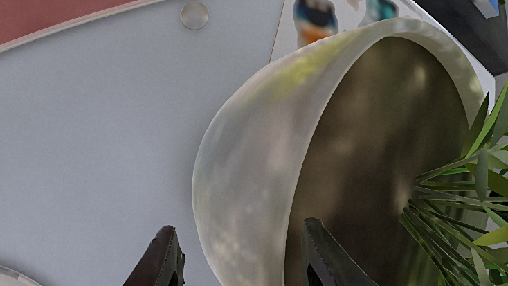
### Check: the small grey disc near [196, 10] lies to the left of the end effector? True or false?
True.

### From where this photo was taken, how far away is the small grey disc near [196, 10] in cm? Leave out the unit.
23.8

### how far up or down should you move the gripper, in its own frame, to line up on the small grey disc near [196, 10] in cm? Leave out the unit. Positive means down.
-2.8

